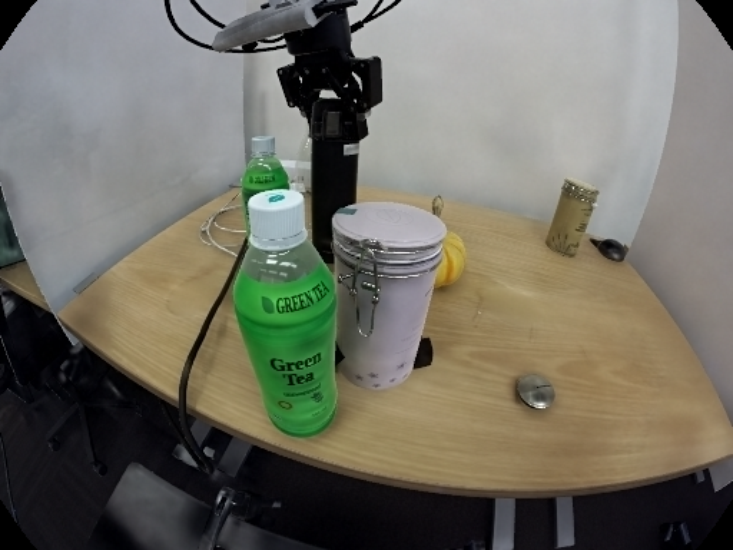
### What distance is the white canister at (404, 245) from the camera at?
19.5 centimeters.

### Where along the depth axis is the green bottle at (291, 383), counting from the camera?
18.2 centimeters.

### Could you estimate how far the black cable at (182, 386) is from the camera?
23.9 centimeters.

